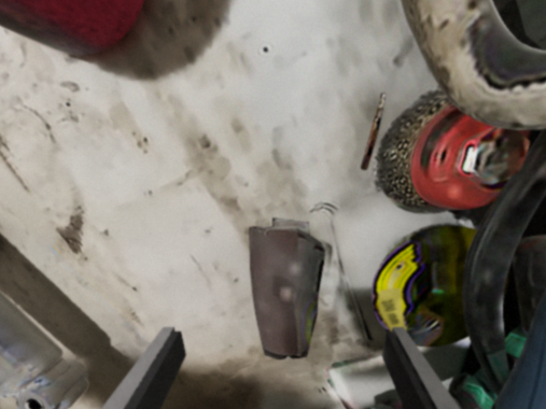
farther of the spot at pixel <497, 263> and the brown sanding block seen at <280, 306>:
The brown sanding block seen at <280, 306>
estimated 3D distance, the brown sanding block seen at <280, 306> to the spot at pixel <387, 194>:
4.3 in
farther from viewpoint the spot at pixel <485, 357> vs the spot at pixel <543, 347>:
The spot at pixel <485, 357>
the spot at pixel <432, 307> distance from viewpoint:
6.2 in
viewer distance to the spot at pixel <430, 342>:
6.3 in
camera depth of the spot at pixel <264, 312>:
7.1 in
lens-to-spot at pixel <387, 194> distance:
6.7 in
